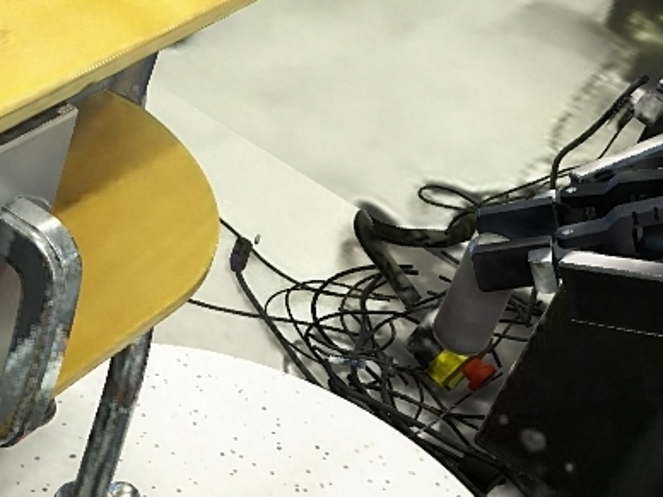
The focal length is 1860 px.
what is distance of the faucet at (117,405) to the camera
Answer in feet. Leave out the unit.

3.1

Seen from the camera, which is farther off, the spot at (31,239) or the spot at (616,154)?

spot at (616,154)

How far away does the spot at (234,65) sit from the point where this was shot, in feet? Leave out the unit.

9.0

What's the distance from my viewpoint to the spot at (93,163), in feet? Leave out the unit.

3.1

